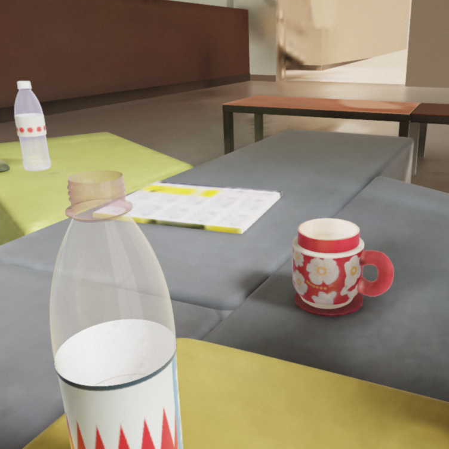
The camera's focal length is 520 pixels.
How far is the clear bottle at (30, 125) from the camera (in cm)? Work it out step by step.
Actual span ≈ 20.0 cm
Edge pixels: (24, 88), (38, 170)
Apparent span = √((38 - 24)² + (170 - 88)²) = 83 px
Depth = focal length × actual span / apparent span = 520 × 20.0 / 83 = 125.3 cm
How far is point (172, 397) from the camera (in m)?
0.297
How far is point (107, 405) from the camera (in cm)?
27.0
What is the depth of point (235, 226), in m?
0.915
